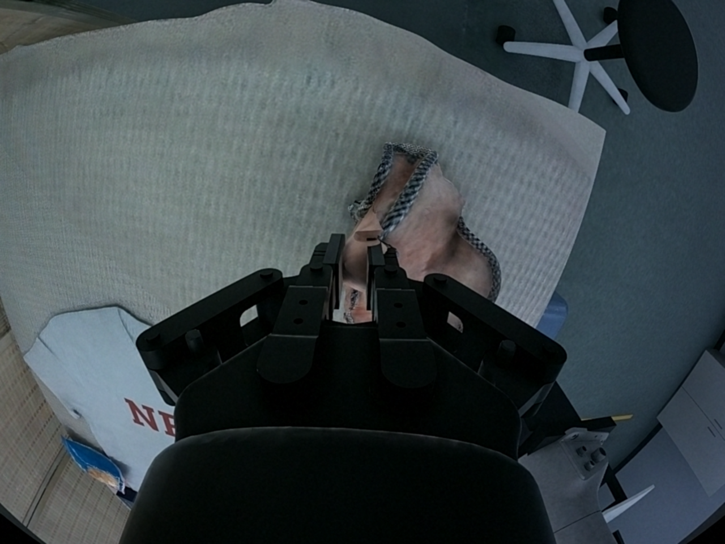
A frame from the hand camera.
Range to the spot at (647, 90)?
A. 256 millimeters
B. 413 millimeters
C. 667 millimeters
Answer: B.
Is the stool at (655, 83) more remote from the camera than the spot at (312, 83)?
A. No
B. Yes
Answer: B.
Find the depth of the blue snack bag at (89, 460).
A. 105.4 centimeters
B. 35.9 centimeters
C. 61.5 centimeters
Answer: B.
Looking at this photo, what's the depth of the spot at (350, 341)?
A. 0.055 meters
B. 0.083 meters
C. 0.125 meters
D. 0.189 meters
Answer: B.
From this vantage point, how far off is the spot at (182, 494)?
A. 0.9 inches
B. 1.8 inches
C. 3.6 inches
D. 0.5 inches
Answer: A.
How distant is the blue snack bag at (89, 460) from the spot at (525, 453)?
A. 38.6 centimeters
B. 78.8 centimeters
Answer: B.
